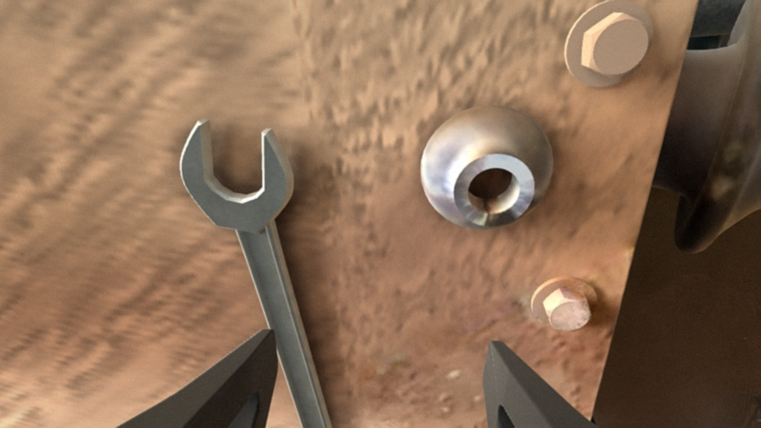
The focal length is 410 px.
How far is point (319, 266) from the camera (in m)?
0.166
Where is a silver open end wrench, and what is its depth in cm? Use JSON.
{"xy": [273, 294], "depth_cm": 16.5}
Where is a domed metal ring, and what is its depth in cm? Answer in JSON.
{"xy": [478, 141], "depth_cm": 12.1}
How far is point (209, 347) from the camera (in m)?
0.194
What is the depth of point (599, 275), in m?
0.156
